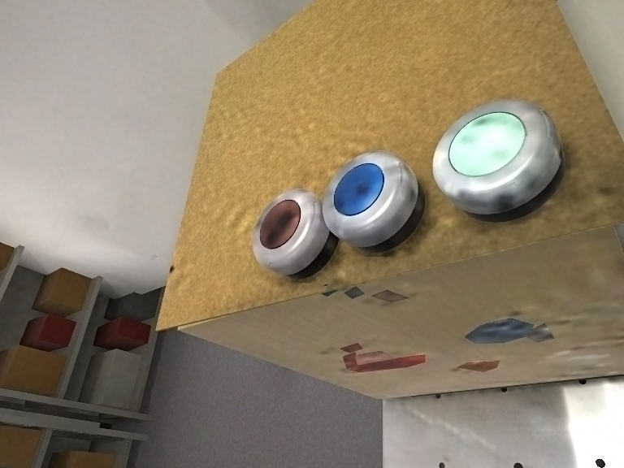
Tell me the distance from the viewpoint to the red button lens seen at (271, 237). In millimeters, please.
347 millimetres.
What depth does the camera see the blue button lens seen at (351, 200) at? In millimeters, please.
306 millimetres.
Where along the depth axis is the light green button lens seen at (478, 149), counting from the camera? In millimeters, please.
256 millimetres.
pixel (143, 214) vs the silver button seen at (476, 199), which is further away
Pixel (143, 214).
